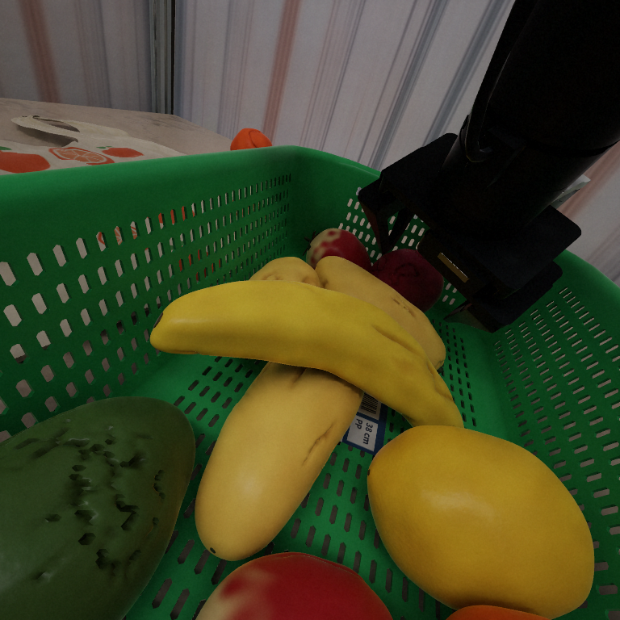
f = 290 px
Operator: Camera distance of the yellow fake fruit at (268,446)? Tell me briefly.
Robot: The depth is 10.4 centimetres.
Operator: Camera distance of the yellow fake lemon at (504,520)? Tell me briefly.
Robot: The depth is 9.2 centimetres.
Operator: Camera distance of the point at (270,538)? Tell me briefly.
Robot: The depth is 9.7 centimetres.
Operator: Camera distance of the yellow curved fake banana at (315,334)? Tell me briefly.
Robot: The depth is 10.8 centimetres.
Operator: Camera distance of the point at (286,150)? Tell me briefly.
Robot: The depth is 23.3 centimetres.
